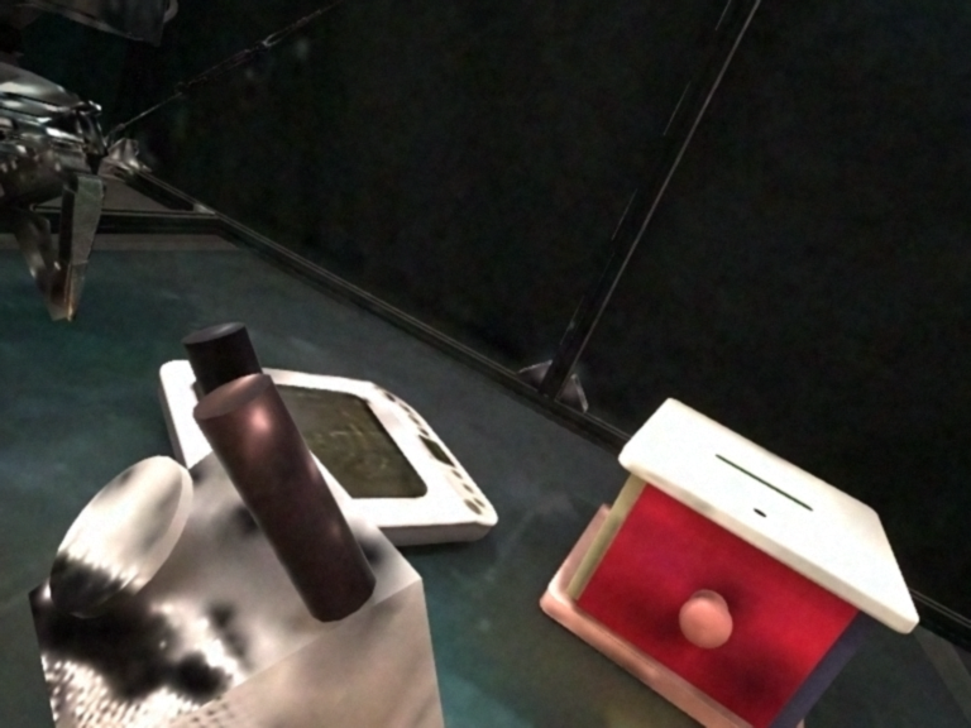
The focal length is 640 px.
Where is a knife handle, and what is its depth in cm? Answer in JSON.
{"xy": [250, 429], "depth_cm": 11.9}
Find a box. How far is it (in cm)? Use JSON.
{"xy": [651, 576], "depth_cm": 33.9}
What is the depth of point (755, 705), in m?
0.33
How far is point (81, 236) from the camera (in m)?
0.32
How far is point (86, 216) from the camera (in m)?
0.32
